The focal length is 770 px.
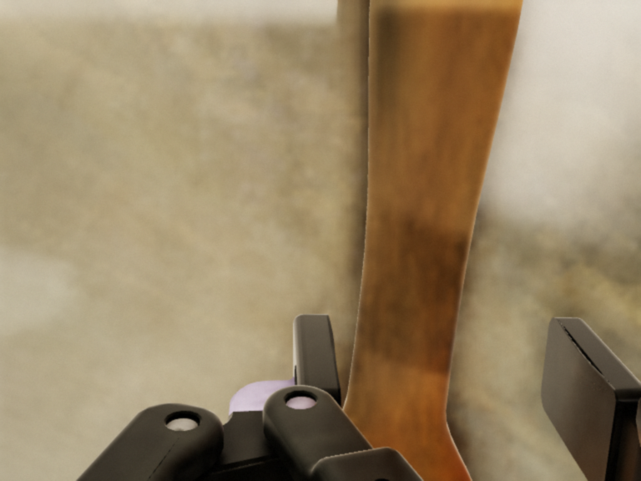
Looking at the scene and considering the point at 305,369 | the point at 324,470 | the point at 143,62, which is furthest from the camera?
the point at 143,62

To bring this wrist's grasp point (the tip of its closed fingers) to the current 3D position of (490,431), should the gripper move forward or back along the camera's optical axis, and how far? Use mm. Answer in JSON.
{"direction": "forward", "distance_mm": 34}

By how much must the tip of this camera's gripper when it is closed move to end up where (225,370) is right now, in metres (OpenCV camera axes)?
(-0.050, 0.009, 0.030)

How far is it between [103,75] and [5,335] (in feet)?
0.261

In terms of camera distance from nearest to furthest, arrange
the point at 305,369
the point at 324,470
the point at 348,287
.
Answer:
the point at 324,470 < the point at 305,369 < the point at 348,287

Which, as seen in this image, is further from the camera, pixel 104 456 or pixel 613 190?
pixel 613 190

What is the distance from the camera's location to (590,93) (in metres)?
0.158

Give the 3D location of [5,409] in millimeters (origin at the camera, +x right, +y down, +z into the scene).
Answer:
(-88, 47, 216)

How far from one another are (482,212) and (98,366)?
10.8 centimetres

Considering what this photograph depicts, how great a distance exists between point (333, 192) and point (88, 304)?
0.070 metres

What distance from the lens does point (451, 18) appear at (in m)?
0.136

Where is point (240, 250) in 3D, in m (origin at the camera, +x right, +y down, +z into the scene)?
(-0.019, 0.002, 0.184)

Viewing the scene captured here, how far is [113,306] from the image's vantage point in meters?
0.195

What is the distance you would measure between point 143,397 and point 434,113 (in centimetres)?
11.7

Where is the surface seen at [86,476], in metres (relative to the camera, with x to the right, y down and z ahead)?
(-0.031, 0.031, 0.102)

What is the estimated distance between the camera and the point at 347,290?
0.617ft

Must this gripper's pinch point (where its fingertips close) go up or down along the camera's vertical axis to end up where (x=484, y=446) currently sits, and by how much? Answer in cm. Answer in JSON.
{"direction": "down", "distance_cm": 3.1}

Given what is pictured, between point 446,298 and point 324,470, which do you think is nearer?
point 324,470

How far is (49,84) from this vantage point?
0.167 metres

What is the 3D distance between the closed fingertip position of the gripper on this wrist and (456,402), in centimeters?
3.6

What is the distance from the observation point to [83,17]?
6.25 inches

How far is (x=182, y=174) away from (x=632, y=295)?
10.8 cm

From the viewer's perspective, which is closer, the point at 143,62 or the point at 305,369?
the point at 305,369

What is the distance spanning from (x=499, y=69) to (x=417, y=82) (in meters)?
0.015

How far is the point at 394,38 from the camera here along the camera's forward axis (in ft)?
0.455

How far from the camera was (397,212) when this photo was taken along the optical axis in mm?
154

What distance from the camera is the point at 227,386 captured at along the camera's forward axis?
206 millimetres
